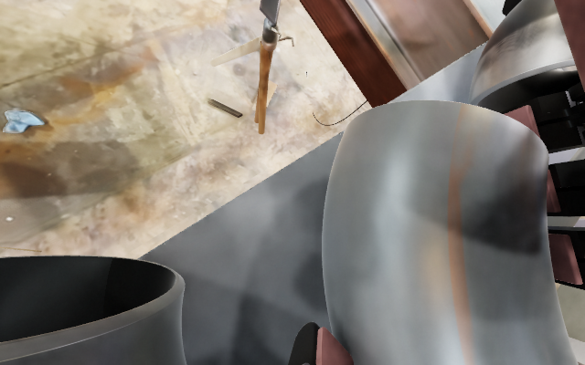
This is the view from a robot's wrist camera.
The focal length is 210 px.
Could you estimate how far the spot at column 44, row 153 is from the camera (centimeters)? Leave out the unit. 112.9
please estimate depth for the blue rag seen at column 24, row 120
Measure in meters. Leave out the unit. 1.112
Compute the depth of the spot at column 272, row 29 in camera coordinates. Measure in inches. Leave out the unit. 29.6
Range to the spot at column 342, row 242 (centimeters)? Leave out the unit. 10.5
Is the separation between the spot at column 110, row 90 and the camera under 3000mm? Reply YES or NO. YES
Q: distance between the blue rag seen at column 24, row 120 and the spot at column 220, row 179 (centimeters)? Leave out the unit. 106.0
